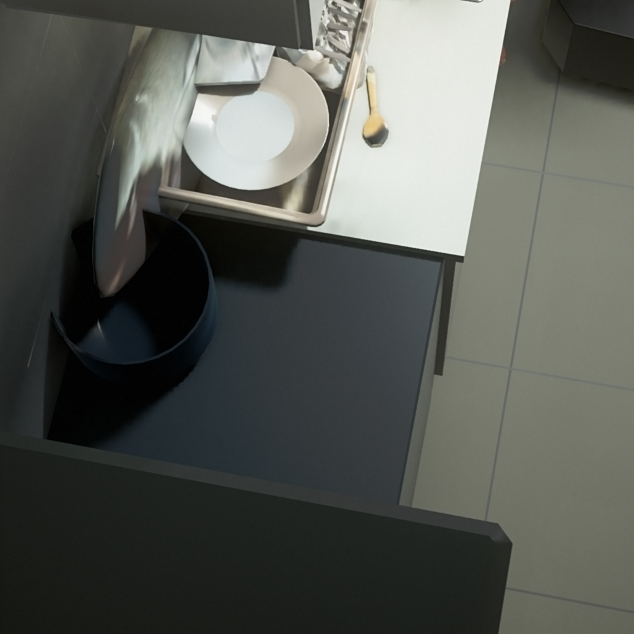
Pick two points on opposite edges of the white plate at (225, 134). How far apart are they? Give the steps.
Real size ~ 22.4 cm
Edges: (188, 155), (325, 101)
Apparent size = sqrt((325 - 188)**2 + (155 - 101)**2) = 147 px
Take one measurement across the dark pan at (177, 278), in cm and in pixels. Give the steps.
Real size ~ 25.9 cm
Edges: (116, 383), (161, 212)
Apparent size = sqrt((161 - 116)**2 + (383 - 212)**2) = 177 px
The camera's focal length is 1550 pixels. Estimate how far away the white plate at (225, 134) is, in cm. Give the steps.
Depth = focal length * real size / apparent size = 1550 * 22.4 / 147 = 236.2 cm
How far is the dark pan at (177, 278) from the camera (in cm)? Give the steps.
Depth = focal length * real size / apparent size = 1550 * 25.9 / 177 = 226.8 cm
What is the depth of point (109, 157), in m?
2.19
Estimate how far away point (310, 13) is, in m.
1.69
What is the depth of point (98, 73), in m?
2.27
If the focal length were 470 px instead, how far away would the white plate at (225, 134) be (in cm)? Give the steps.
Depth = focal length * real size / apparent size = 470 * 22.4 / 147 = 71.6 cm
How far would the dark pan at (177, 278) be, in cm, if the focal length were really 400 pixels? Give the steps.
Depth = focal length * real size / apparent size = 400 * 25.9 / 177 = 58.5 cm
